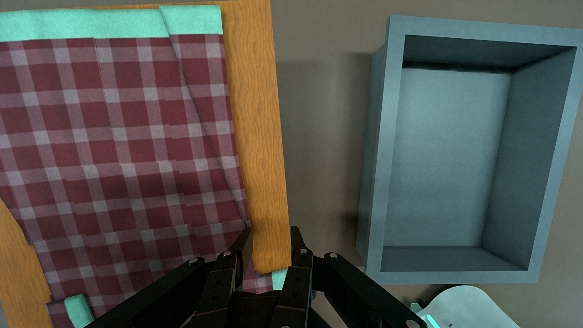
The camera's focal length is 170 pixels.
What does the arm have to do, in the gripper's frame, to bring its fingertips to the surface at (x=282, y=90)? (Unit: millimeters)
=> 8 mm to the right, 184 mm up and 139 mm forward in the hand's frame.
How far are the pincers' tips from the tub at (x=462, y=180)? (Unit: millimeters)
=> 375 mm, roughly.
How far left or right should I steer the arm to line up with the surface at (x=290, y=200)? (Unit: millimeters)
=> About 22 mm to the right.
